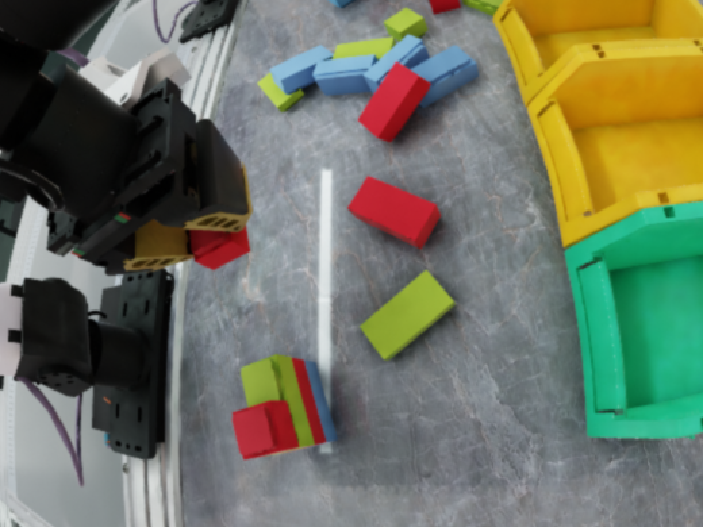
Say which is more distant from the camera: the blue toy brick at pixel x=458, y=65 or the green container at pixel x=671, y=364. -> The blue toy brick
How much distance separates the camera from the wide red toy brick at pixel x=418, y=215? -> 11.4 inches
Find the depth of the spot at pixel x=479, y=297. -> 10.9 inches
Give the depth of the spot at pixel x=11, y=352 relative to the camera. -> 8.6 inches
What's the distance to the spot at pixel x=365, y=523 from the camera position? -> 10.0 inches
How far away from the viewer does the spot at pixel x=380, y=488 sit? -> 10.2 inches
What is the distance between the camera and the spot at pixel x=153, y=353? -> 14.2 inches
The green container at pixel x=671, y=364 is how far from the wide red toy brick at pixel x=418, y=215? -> 8.3 inches
